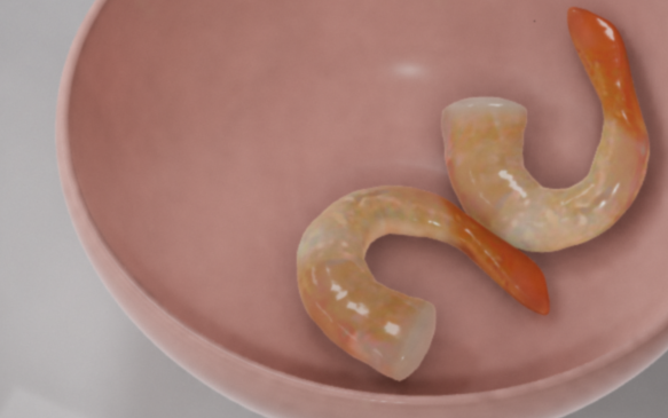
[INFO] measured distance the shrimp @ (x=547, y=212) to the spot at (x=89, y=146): 3.7 inches
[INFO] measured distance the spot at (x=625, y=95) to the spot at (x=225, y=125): 3.3 inches
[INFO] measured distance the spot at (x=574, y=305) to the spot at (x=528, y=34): 2.4 inches
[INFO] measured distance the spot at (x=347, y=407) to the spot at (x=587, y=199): 3.5 inches
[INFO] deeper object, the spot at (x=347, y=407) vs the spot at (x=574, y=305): the spot at (x=574, y=305)
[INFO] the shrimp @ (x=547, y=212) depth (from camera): 14.7 inches
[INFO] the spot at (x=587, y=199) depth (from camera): 14.6 inches
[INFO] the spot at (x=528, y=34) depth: 15.6 inches
